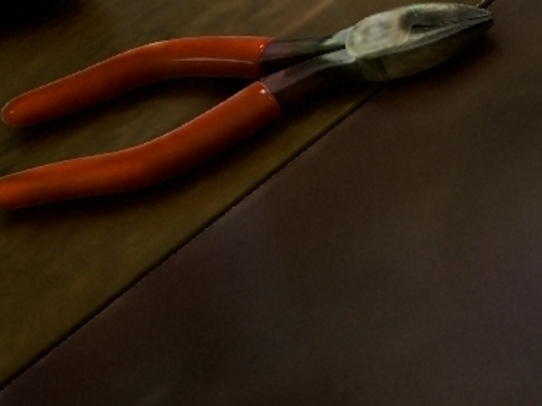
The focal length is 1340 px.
Which of the red pliers near (312, 65) and the surface at (129, 23) is the camera farther from?
1: the surface at (129, 23)
2: the red pliers near (312, 65)
1: the surface at (129, 23)

Depth to the surface at (431, 7), please.
1: 106 mm
2: 325 mm
3: 185 mm
2: 325 mm

Work out whether the surface at (112, 343) or the surface at (486, 382) is the more distant one.
1: the surface at (486, 382)
2: the surface at (112, 343)
2: the surface at (112, 343)

